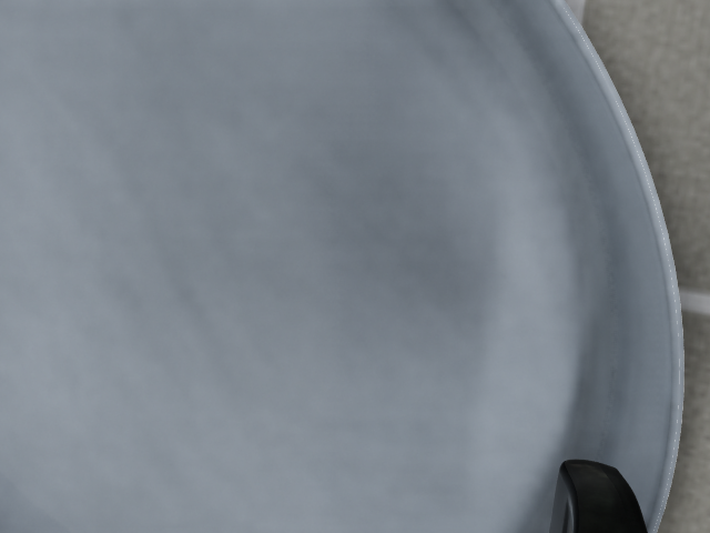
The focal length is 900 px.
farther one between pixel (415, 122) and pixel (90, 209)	pixel (90, 209)
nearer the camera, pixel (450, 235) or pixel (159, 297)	pixel (450, 235)
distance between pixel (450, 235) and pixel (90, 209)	66 millimetres
